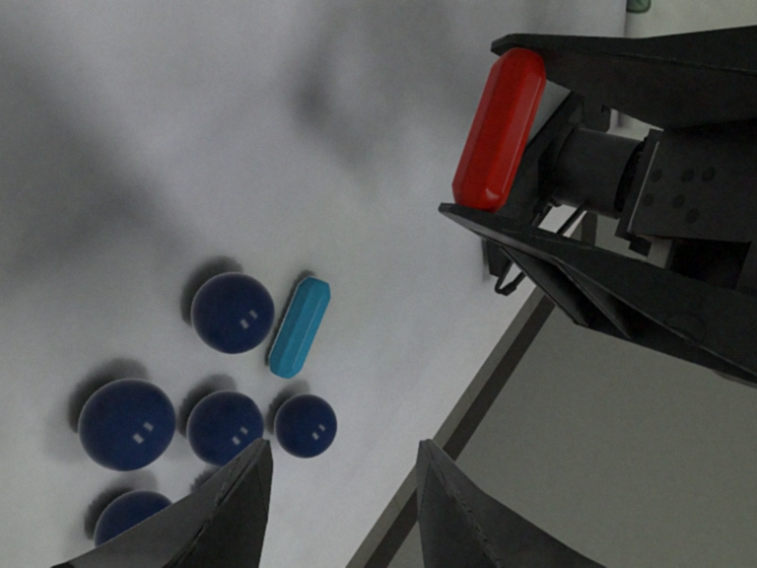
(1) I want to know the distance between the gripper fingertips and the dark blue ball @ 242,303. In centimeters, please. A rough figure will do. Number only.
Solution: 11
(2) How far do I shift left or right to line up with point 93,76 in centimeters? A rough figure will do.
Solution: 8 left
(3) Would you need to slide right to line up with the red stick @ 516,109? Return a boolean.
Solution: True
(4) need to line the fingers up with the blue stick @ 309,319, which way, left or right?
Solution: left
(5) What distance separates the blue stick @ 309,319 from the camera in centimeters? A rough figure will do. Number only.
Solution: 29
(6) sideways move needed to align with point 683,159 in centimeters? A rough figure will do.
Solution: 12 right
